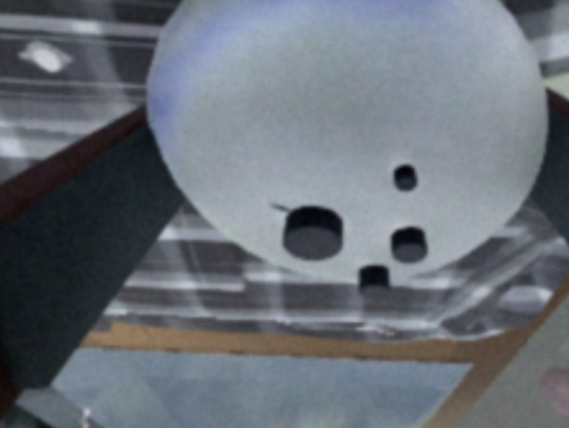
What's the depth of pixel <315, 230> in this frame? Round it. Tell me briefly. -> From where the picture was taken, pixel <315, 230> is about 8 cm away.
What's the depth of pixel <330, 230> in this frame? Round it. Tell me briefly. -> From where the picture was taken, pixel <330, 230> is about 8 cm away.
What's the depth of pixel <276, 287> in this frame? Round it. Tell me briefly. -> From where the picture was taken, pixel <276, 287> is about 25 cm away.
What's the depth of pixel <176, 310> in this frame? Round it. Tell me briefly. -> From where the picture was taken, pixel <176, 310> is about 28 cm away.
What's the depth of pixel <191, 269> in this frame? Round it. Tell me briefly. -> From where the picture was taken, pixel <191, 269> is about 24 cm away.
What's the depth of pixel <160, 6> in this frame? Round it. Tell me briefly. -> From where the picture was taken, pixel <160, 6> is about 12 cm away.
